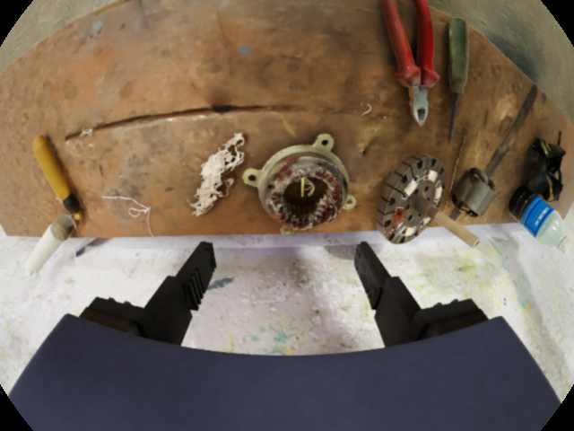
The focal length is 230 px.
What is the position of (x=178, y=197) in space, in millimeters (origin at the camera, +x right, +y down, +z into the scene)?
(-142, -24, 275)

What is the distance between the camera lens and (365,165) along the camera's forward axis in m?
0.273

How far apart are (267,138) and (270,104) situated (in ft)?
0.127

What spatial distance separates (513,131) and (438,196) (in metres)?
0.221

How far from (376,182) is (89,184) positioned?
0.409 m

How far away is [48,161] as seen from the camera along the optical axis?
18.9 centimetres

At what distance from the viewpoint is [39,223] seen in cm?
26.5

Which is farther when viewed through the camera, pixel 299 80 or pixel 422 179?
pixel 422 179

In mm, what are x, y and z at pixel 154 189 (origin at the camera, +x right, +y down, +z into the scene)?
(-173, -33, 264)

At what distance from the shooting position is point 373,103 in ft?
0.741

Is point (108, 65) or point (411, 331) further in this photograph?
point (108, 65)

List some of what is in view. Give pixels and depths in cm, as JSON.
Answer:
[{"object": "red handled pliers", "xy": [417, 84], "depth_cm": 19.1}, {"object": "plastic bottle", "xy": [543, 219], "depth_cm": 24.5}, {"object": "large stator", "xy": [311, 215], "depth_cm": 26.7}, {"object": "long dark metal strip", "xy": [523, 114], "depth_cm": 22.0}, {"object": "grey motor stator", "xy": [421, 207], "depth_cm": 25.7}, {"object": "screwdriver", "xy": [461, 33], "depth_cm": 14.7}]

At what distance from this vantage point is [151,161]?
241 millimetres

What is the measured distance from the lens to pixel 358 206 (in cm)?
30.8

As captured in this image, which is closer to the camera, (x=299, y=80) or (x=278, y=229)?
(x=299, y=80)

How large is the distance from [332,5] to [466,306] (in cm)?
26.2

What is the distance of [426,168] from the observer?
24.6cm

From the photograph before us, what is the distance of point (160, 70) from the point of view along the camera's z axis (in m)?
0.182
